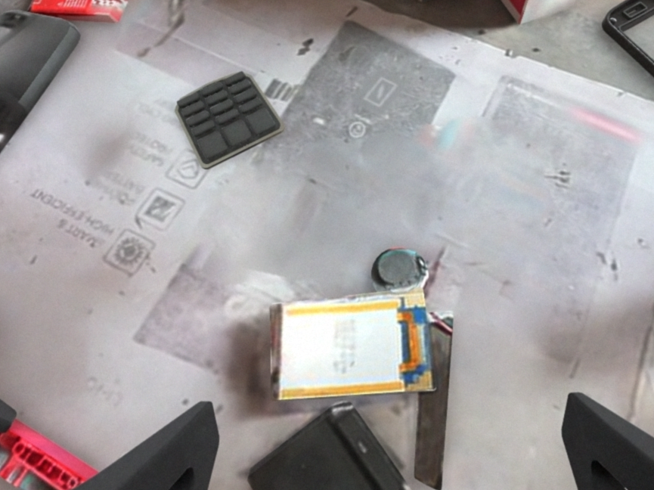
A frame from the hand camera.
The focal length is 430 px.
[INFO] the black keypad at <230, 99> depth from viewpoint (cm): 21.4
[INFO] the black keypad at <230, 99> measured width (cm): 4.3
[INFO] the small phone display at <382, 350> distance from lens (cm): 16.7
